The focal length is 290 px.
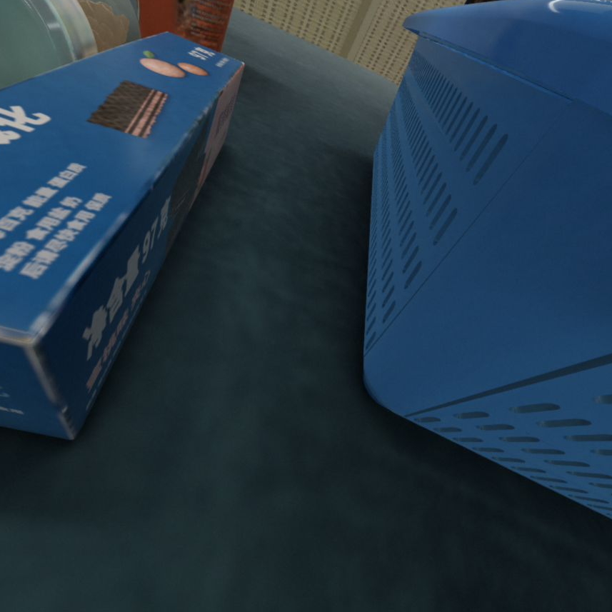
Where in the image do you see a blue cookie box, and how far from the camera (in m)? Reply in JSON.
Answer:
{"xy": [45, 282], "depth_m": 0.038}

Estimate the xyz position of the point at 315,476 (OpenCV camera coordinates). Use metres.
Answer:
(0.000, 0.053, 0.097)

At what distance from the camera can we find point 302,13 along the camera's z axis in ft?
3.257

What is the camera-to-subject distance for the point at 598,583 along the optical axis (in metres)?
0.125

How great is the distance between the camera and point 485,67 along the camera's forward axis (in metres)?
0.086

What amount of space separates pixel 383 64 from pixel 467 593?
1555mm

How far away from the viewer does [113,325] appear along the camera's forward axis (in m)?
0.069

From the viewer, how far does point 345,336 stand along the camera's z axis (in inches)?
5.55

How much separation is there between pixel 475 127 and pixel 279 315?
0.293ft

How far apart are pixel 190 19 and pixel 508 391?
0.369 meters

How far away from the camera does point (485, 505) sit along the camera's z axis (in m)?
0.122

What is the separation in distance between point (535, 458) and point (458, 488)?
0.100 ft

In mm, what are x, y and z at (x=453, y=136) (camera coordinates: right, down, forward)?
(41, -52, 94)

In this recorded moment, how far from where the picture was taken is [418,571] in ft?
0.315

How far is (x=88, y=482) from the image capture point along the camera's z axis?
0.217 feet

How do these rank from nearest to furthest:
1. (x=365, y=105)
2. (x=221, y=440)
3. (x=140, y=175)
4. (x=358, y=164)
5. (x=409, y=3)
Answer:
(x=140, y=175) → (x=221, y=440) → (x=358, y=164) → (x=365, y=105) → (x=409, y=3)

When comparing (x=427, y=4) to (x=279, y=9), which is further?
(x=427, y=4)

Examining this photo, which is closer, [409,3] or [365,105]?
[365,105]
